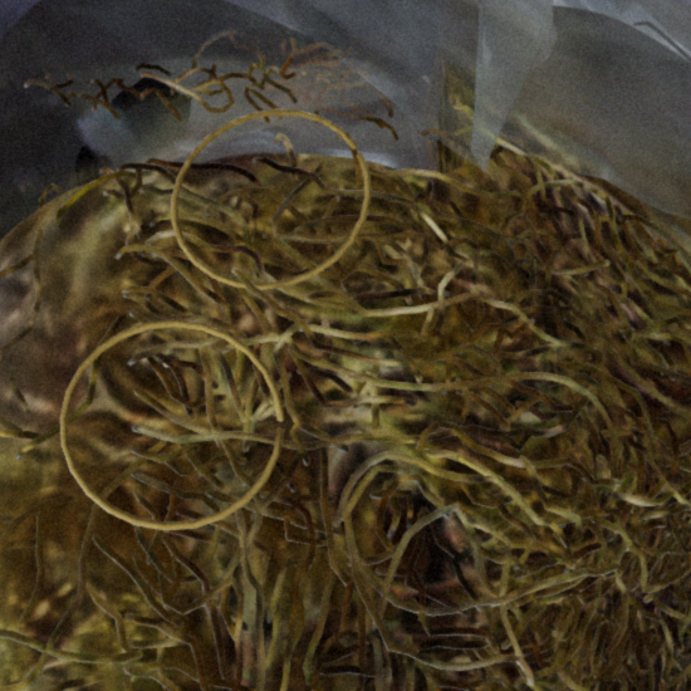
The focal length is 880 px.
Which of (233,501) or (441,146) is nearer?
(233,501)

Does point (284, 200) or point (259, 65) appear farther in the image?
point (259, 65)

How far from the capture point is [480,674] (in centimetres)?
13.1

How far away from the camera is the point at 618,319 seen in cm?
14.8

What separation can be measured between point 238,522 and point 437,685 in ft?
0.116

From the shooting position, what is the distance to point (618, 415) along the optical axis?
13.6 centimetres

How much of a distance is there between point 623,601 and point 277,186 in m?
0.084

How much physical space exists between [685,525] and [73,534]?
0.095m

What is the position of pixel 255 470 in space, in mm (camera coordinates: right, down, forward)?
(-13, 17, 125)

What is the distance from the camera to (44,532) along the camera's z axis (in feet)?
0.424

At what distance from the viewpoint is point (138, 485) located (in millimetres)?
130

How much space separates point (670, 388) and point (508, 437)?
37mm

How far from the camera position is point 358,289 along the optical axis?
0.136m

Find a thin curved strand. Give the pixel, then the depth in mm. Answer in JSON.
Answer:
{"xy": [99, 348], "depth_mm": 126}

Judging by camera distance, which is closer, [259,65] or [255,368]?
[255,368]

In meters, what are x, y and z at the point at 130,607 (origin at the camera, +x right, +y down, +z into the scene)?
(-0.030, 0.036, 0.128)

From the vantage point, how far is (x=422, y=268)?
134mm

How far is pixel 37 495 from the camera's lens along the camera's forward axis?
130mm
